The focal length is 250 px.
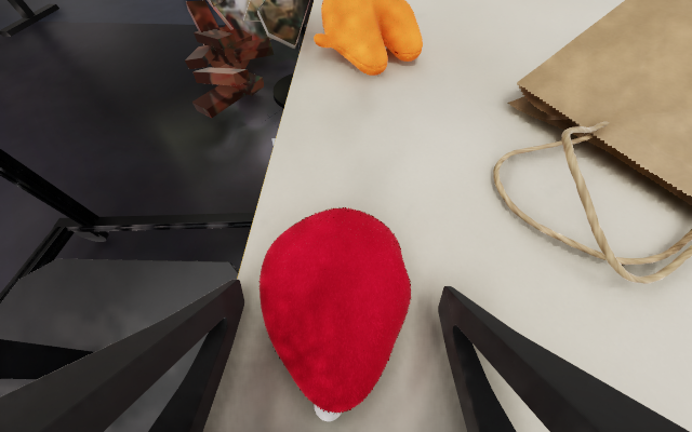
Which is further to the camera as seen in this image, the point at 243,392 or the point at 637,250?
the point at 637,250

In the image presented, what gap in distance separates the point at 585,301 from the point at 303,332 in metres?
0.135

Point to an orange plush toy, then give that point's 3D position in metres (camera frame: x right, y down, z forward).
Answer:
[371, 32], at (0.022, -0.159, 0.218)

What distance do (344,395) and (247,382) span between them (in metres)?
0.045

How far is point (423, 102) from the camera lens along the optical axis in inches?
8.41

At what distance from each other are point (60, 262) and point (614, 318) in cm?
108.3

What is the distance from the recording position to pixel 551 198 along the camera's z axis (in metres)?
0.157

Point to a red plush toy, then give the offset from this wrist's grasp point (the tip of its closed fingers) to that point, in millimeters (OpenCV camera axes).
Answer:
[335, 260], offset (-2, -17, -17)

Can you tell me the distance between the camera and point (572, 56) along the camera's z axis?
7.19 inches

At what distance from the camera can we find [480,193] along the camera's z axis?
159 mm

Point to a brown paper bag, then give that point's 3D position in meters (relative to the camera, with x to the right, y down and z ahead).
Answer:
(649, 65), at (0.200, -0.099, 0.166)

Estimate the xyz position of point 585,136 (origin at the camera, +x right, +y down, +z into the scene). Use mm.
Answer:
(161, -53, 169)

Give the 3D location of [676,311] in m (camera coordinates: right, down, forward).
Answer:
(0.157, 0.045, 0.120)

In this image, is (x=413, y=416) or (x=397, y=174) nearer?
(x=413, y=416)

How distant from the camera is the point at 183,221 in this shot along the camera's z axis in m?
0.905

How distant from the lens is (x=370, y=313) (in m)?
0.087

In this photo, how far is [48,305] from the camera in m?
0.632

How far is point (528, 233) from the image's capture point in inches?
5.62

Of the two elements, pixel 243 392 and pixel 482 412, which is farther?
pixel 243 392

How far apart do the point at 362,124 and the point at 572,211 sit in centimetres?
14.7
